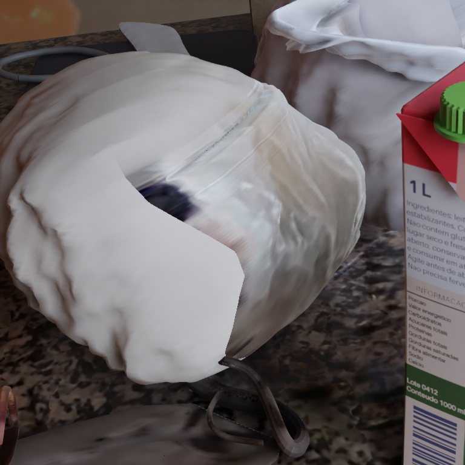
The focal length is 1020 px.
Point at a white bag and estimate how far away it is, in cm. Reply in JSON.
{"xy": [122, 241], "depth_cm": 52.7}
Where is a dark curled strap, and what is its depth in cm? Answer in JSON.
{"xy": [234, 397], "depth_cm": 57.5}
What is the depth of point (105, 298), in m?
0.546
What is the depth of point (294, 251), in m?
0.552
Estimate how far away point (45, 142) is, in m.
0.558
